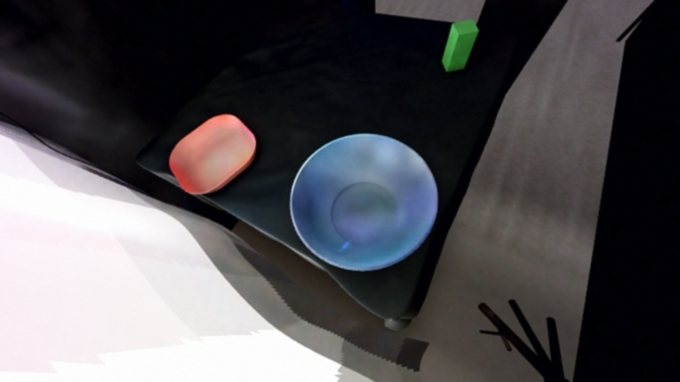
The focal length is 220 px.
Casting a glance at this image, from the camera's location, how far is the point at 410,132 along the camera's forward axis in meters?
0.33

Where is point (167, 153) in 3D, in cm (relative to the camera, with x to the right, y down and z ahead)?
(-31.3, -6.8, 39.1)

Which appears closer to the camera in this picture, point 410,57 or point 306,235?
point 306,235

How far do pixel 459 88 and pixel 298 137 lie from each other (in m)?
0.27

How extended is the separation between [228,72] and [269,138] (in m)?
0.22

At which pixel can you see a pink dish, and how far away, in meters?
[234,141], 0.373 meters

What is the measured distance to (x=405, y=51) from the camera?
0.40 metres

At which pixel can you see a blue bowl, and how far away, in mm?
(363, 193), 291 mm

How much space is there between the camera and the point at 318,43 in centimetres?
45.2

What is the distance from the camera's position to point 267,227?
30.0 centimetres

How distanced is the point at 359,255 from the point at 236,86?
0.41 metres

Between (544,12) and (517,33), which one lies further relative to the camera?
(544,12)

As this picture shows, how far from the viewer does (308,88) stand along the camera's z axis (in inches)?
15.78

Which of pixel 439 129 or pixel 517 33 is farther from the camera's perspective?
pixel 517 33

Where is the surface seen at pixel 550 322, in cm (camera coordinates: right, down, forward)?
(74.3, 46.5, 76.1)

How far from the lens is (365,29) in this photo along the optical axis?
446 millimetres

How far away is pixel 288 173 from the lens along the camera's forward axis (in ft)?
1.09

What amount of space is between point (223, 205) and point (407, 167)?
0.889ft

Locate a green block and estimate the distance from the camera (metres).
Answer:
(458, 34), 0.310 metres

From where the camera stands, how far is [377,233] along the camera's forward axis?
266 mm
